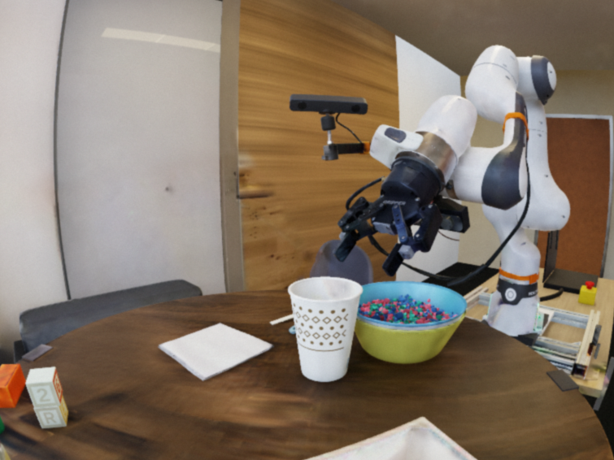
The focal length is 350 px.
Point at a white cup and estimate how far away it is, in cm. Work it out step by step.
Location: (328, 325)
Opposite edges: (295, 329), (354, 329)
Apparent span = 354 - 295 = 59 px
Physical span ≈ 7.0 cm
Depth = focal length · physical span / apparent span = 350 · 7.0 / 59 = 41.5 cm
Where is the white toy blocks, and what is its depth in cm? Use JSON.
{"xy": [41, 391], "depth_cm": 26.3}
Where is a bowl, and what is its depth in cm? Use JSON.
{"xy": [425, 292], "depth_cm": 52.8}
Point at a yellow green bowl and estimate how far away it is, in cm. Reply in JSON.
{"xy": [392, 348], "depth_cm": 41.1}
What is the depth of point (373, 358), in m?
0.450
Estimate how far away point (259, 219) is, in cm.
226.3
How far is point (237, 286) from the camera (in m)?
2.189
